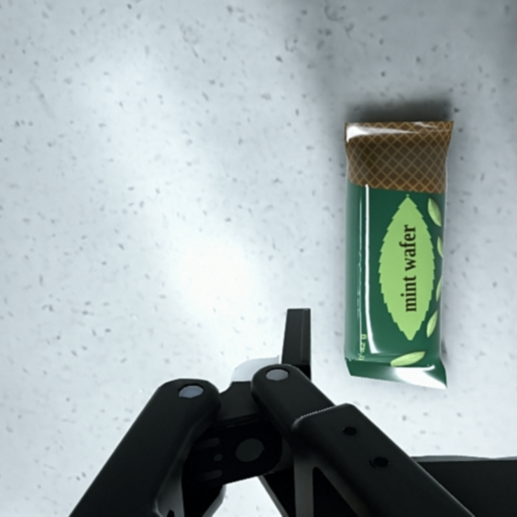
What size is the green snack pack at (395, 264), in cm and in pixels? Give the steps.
True size ≈ 12.2 cm
Edge pixels: (392, 381), (399, 122)
Size in pixels = √((399 - 392)² + (381 - 122)²) = 259 px
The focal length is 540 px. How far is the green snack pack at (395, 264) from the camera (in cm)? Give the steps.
Depth = focal length · true size / size in pixels = 540 · 12.2 / 259 = 25.4 cm
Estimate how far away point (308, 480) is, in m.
0.097
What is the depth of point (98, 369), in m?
0.277
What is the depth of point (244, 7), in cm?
22.3
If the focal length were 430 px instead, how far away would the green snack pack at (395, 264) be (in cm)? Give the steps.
Depth = focal length · true size / size in pixels = 430 · 12.2 / 259 = 20.3 cm
